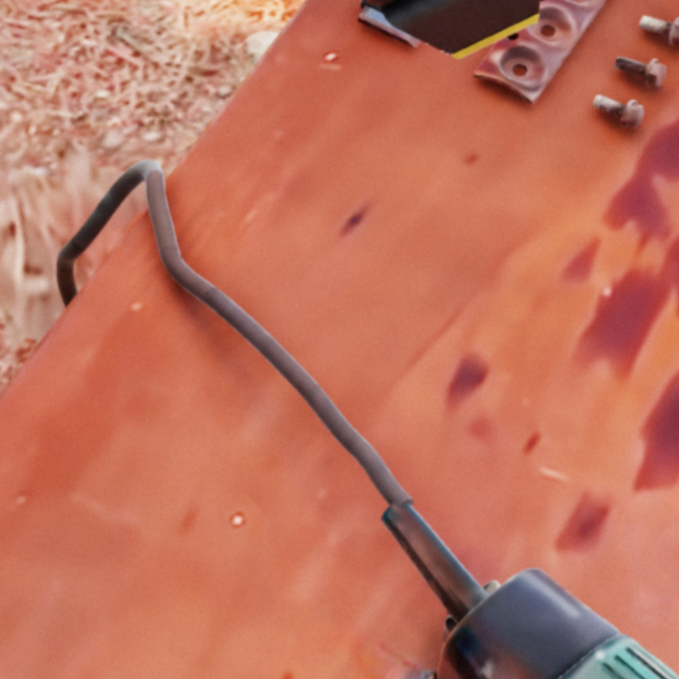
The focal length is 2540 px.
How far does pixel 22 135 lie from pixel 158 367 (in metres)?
1.06

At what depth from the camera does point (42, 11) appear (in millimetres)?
2129

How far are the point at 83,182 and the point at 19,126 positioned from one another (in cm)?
7.4

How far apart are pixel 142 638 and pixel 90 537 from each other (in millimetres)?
48

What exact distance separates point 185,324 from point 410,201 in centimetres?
11.1

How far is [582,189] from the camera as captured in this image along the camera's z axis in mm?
1065

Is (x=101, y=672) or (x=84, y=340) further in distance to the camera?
(x=84, y=340)

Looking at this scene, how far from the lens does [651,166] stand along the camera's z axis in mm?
1073

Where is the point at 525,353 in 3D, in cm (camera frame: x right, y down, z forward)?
(7.5, 0.6, 101.7)

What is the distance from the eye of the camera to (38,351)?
3.315 ft

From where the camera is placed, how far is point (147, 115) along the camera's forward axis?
81.37 inches

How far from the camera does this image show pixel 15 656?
36.80 inches

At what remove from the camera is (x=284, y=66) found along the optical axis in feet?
3.60

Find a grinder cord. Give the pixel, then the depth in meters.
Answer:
(368, 456), 0.936 meters

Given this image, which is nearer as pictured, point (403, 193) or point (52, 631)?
point (52, 631)

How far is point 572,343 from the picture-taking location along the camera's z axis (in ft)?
3.35

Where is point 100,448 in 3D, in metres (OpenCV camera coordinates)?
(-0.092, 0.042, 0.986)

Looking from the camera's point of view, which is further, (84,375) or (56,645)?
(84,375)
